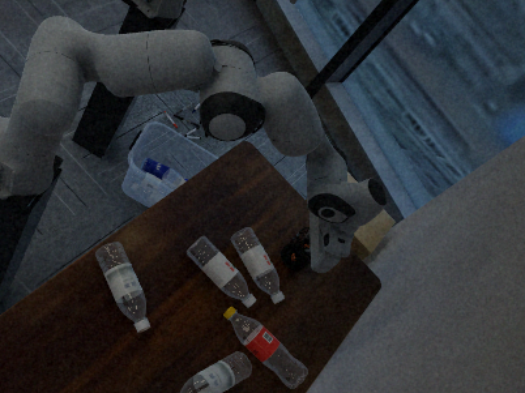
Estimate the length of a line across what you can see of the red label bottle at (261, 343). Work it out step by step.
Real size ≈ 22.6 cm
Edge pixels: (232, 315), (302, 382)
Size in pixels = √((302 - 232)² + (382 - 315)²) = 97 px
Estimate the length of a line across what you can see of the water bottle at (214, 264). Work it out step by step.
Real size ≈ 19.0 cm
Edge pixels: (193, 242), (247, 298)
Size in pixels = √((247 - 193)² + (298 - 242)²) = 78 px
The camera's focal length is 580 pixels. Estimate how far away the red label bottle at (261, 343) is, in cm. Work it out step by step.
Depth = focal length · real size / size in pixels = 580 · 22.6 / 97 = 135.1 cm
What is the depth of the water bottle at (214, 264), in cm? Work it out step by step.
Depth = focal length · real size / size in pixels = 580 · 19.0 / 78 = 141.3 cm
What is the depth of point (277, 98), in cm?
108.5
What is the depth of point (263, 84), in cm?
109.9
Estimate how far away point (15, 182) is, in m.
1.27
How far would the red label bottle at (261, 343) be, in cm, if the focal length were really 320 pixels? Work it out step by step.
Depth = focal length · real size / size in pixels = 320 · 22.6 / 97 = 74.6 cm
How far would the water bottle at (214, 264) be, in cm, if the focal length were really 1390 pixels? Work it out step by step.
Depth = focal length · real size / size in pixels = 1390 · 19.0 / 78 = 338.6 cm
